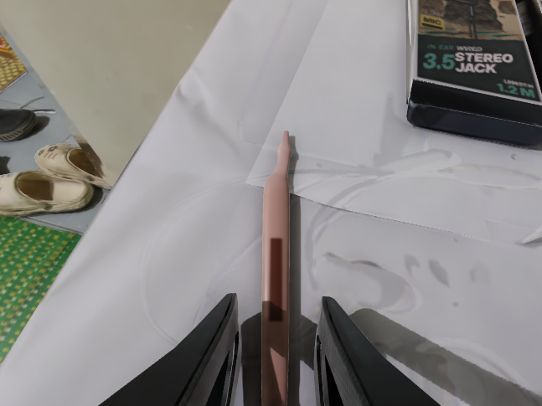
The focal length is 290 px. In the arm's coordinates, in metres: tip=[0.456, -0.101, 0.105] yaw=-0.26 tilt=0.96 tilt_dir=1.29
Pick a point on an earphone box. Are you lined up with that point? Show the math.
Earphone box: at (450, 38)
Going straight down, the gripper lands at: (276, 314)
Gap right in the picture ≈ 0.098 m
Gap up in the picture ≈ 0.156 m
Picture right, in the arm's axes = (cos(yaw), sin(yaw)) = (cos(-0.26), sin(-0.26)) = (0.966, -0.257)
Picture up, in the arm's axes = (-sin(yaw), cos(yaw)) = (0.257, 0.966)
Move = gap right · picture right + gap up · picture up = 0.098 · (0.966, -0.257) + 0.156 · (0.257, 0.966) = (0.135, 0.126) m
New position = tip + move = (0.456, -0.101) + (0.135, 0.126) = (0.591, 0.025) m
Distance to move = √(0.135² + 0.126²) = 0.185 m
Lined up (within 0.02 m)? 0.185 ≥ 0.02, so no
